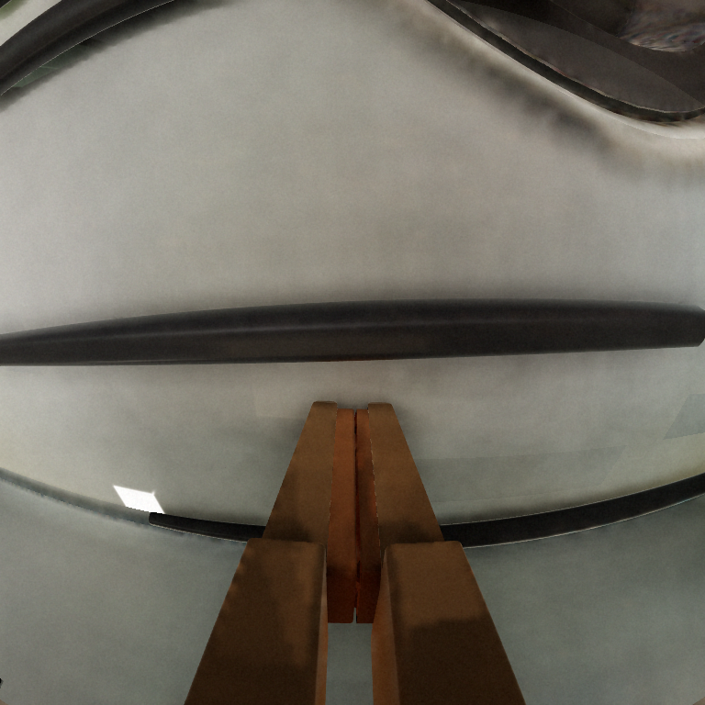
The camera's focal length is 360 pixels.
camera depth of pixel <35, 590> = 6.1 cm
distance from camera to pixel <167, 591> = 7.5 cm
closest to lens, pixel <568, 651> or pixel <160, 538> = pixel <568, 651>
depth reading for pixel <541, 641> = 6.5 cm
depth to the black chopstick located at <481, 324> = 4.7 cm
